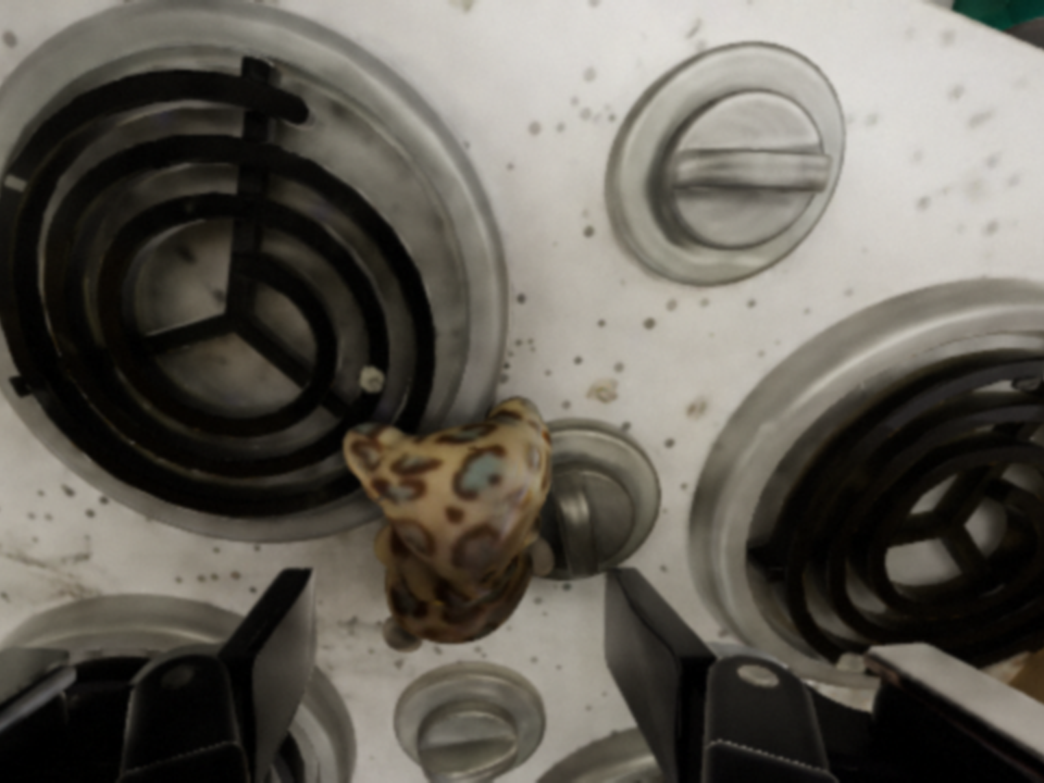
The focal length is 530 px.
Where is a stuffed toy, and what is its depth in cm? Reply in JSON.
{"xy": [455, 577], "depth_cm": 11.8}
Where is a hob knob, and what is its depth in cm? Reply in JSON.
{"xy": [747, 164], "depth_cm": 10.8}
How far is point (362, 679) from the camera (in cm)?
18.4
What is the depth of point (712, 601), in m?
0.166
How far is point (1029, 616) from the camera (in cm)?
15.4
